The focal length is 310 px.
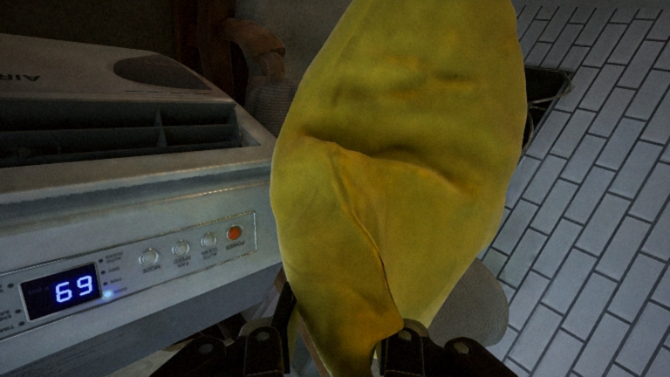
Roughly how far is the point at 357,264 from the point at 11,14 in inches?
40.28

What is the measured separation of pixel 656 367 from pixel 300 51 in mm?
1273

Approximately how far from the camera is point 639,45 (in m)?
1.17

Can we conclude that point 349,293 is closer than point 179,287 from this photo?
Yes

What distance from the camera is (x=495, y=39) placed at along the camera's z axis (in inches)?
8.89

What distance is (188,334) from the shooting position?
0.38 metres

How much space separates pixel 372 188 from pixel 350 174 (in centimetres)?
1.9

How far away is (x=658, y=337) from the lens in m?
0.87

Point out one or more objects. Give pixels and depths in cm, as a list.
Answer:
- yellow pillow (380, 165): 17.9 cm

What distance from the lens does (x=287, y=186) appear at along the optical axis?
17.5 cm

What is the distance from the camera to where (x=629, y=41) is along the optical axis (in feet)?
3.90

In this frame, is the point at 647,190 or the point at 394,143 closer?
the point at 394,143

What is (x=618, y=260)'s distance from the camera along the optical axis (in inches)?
38.15

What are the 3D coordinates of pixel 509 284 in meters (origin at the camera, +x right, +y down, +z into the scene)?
(0.622, 0.340, 1.091)

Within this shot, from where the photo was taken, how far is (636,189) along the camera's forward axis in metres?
1.01

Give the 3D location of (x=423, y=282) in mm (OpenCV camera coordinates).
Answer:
(62, 66, 216)

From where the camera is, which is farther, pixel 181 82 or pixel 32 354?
pixel 181 82

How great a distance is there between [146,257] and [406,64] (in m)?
0.25
